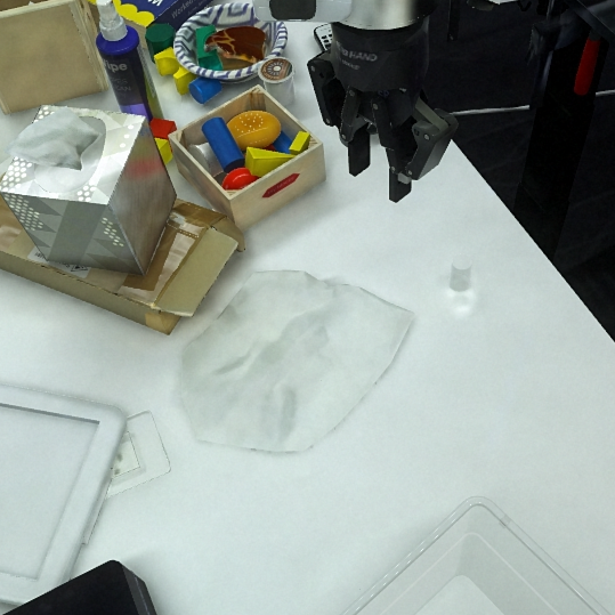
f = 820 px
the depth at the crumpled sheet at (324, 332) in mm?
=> ~868 mm
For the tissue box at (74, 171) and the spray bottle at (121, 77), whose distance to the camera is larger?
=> The spray bottle
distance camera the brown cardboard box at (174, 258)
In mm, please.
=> ~876 mm
